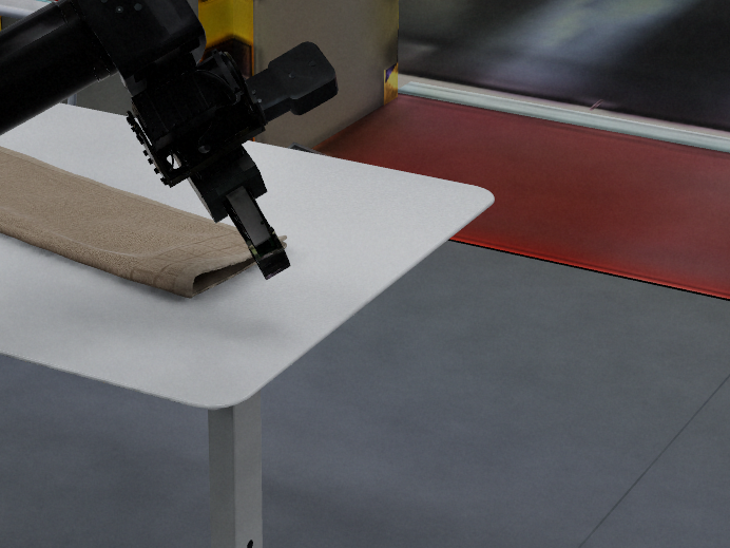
distance from camera to the long brown towel strip at (x=12, y=181) (metres): 2.17
the long brown towel strip at (x=12, y=181) to the spot at pixel (x=391, y=514) dist (metres): 1.11
the spot at pixel (x=391, y=514) or the spot at pixel (x=45, y=211) in front: spot at pixel (x=45, y=211)
